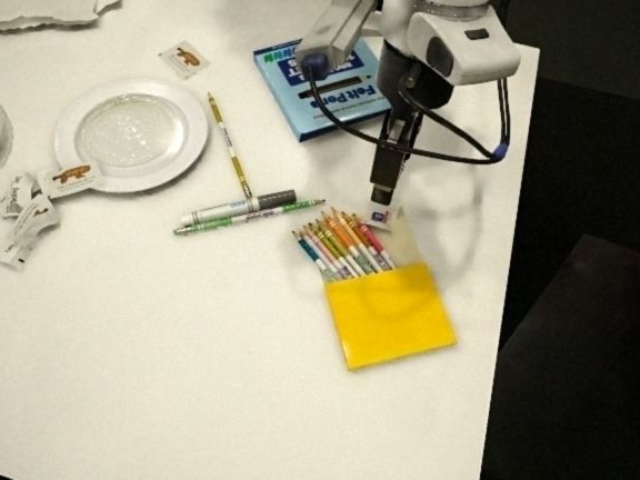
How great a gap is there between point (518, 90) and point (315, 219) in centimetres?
36.9

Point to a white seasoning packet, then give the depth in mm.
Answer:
(71,183), 655 mm

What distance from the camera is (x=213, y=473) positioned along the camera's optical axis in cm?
51.4

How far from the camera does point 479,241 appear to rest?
25.75 inches

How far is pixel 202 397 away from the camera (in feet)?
1.80

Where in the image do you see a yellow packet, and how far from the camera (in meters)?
(390, 320), 0.587 meters

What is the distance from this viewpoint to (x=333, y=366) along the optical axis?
0.57 m

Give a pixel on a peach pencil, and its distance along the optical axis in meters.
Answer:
(343,221), 0.650 meters

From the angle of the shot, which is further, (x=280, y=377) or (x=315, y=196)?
(x=315, y=196)

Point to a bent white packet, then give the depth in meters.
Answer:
(21,228), 0.628 meters

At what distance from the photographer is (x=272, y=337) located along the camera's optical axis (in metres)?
0.58

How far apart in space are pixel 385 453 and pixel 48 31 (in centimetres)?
73.7

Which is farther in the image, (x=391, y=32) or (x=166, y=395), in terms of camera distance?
(x=166, y=395)

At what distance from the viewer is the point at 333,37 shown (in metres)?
0.46

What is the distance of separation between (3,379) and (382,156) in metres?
0.43

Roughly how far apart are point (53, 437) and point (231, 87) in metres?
0.48

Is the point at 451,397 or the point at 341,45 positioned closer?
the point at 341,45

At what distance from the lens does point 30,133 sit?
71.0cm

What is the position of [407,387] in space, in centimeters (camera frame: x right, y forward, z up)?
(8.9, 56.2, -15.0)

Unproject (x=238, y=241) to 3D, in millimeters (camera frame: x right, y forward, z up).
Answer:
(-94, 641, -2)

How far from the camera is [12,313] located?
586 millimetres
